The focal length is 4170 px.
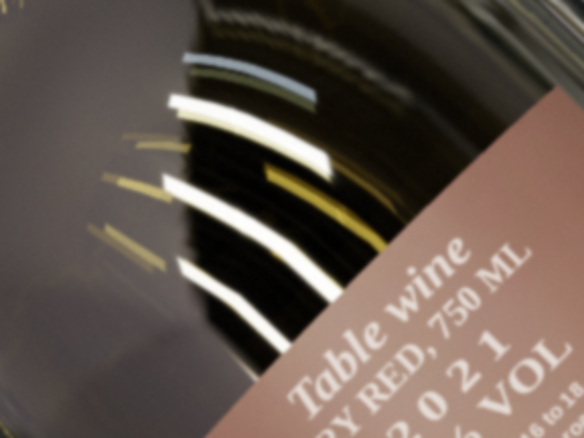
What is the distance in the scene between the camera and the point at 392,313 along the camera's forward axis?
0.391 meters

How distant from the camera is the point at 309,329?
0.391 m

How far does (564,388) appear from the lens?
1.280 ft

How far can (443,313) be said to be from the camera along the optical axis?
39.1 centimetres

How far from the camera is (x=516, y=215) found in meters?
0.395

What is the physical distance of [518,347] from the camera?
39.1 centimetres

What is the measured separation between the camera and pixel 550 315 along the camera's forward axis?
15.43 inches

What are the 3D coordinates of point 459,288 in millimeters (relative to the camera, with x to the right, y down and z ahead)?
(16, 7, 391)

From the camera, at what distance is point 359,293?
391 mm

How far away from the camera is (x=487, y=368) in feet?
1.280

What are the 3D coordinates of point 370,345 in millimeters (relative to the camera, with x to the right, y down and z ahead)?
(7, 12, 391)

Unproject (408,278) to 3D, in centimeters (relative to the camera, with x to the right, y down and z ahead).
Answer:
(1.1, 0.6, 39.1)
